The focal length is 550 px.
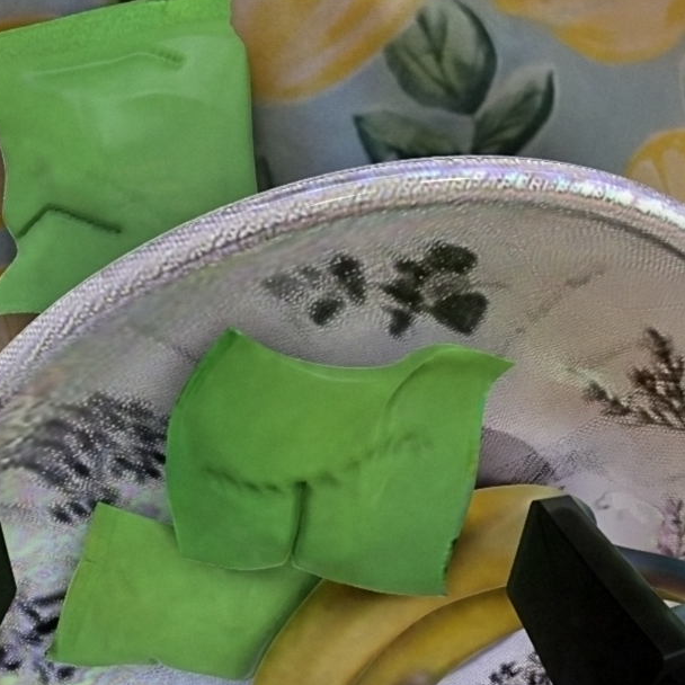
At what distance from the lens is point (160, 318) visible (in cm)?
11.5

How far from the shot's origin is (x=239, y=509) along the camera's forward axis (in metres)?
0.140

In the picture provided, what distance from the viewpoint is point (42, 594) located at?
0.159 metres

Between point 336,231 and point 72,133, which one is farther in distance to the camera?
point 72,133

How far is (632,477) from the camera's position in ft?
0.642

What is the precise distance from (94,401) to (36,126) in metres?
0.081

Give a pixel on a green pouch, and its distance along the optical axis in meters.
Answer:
(396, 523), 0.136 meters

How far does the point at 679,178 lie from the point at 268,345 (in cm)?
16.8

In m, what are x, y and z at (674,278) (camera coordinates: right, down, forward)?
(0.091, -0.015, 0.132)

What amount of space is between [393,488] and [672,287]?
0.306ft

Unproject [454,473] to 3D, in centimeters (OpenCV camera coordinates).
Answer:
(2.9, 3.3, 13.8)

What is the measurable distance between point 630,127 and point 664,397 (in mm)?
93

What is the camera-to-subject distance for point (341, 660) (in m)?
0.174

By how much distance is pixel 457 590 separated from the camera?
6.34 inches

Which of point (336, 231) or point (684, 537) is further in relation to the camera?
point (684, 537)

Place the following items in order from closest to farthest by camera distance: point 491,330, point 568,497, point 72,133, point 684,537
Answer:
point 568,497, point 72,133, point 491,330, point 684,537

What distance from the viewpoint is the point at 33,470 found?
5.20 inches

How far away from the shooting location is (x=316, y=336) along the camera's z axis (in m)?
0.144
